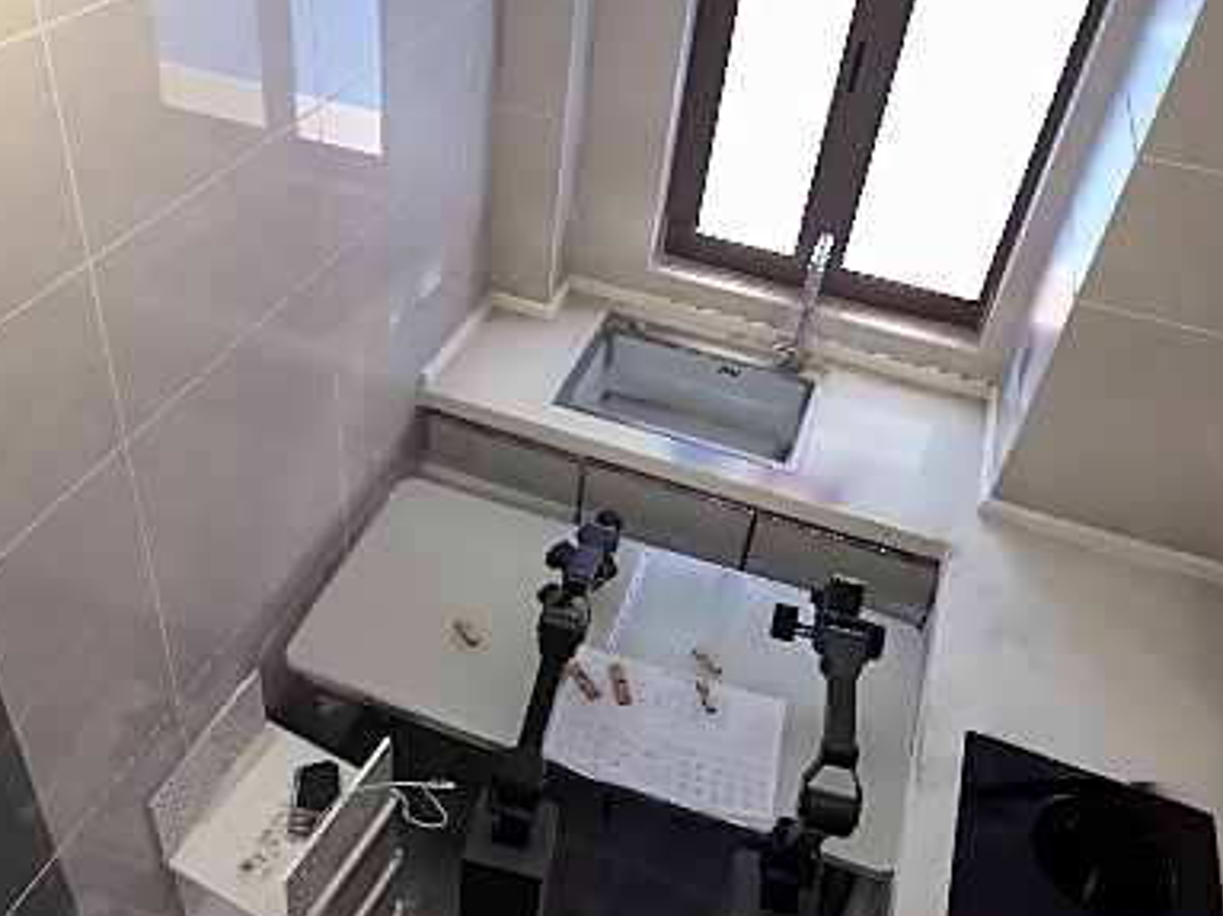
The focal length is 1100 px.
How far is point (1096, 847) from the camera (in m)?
1.772
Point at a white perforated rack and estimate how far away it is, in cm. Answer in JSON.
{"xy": [253, 847], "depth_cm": 208.4}
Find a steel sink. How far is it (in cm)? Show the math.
Location: (653, 378)
Opposite edges: (581, 356), (814, 423)
Size in pixels = sqrt((814 - 581)^2 + (423 - 356)^2) = 242 px
Physical size ≈ 60.1 cm
Distance = focal length * physical size / size in pixels = 1100 * 60.1 / 242 = 273.2 cm
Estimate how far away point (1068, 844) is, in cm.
178.0
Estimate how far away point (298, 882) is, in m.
1.893
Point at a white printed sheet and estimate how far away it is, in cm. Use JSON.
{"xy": [659, 754], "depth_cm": 204.6}
